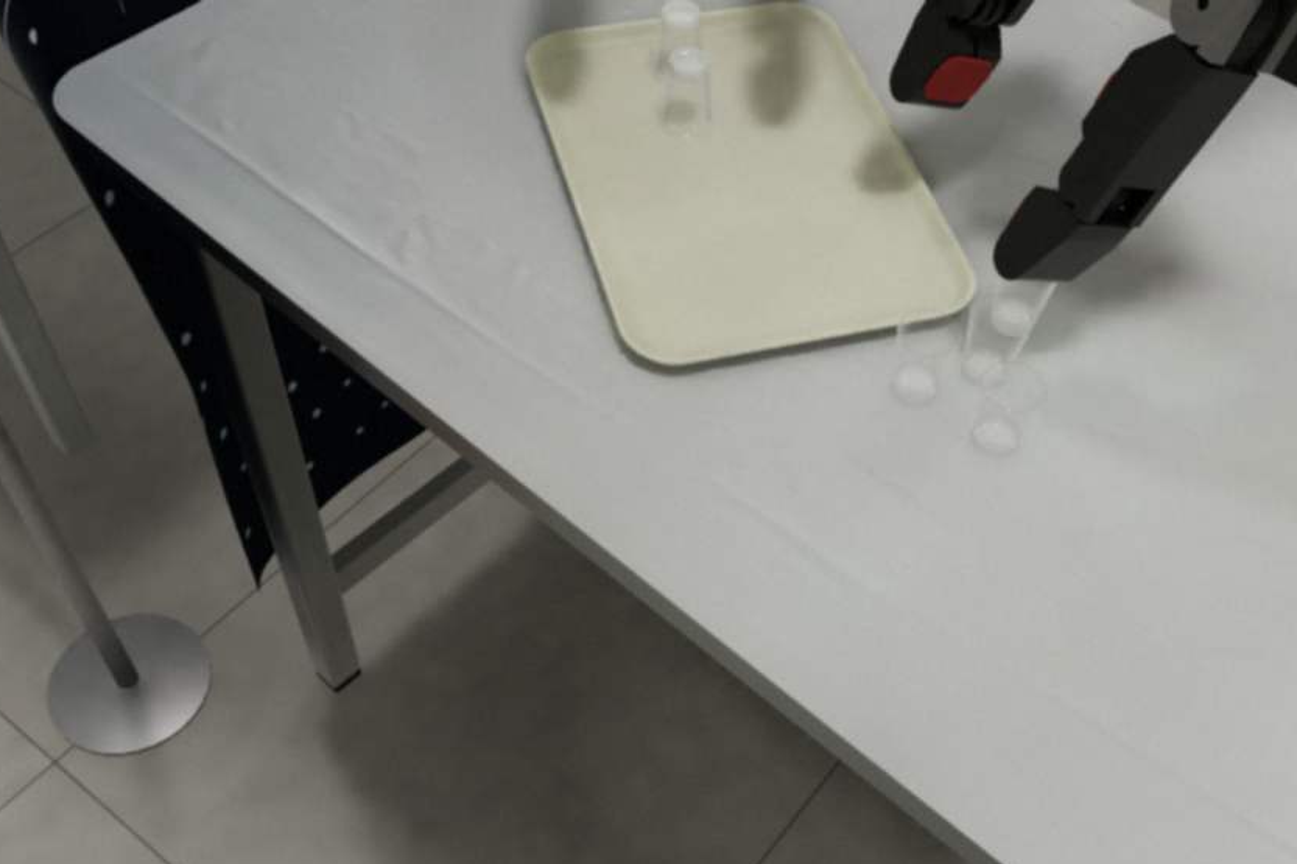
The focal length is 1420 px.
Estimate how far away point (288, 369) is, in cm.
118.4
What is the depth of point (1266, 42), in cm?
61.1
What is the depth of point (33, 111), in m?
1.930
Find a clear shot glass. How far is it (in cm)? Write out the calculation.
Position in the image: (933, 354)
Edge pixels: (898, 396), (939, 311)
Size in pixels = √((939 - 898)² + (396 - 311)²) = 94 px
Actual size ≈ 5.0 cm
Depth = focal length × actual size / size in pixels = 1420 × 5.0 / 94 = 75.5 cm
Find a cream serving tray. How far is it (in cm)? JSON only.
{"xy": [804, 165], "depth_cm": 85.1}
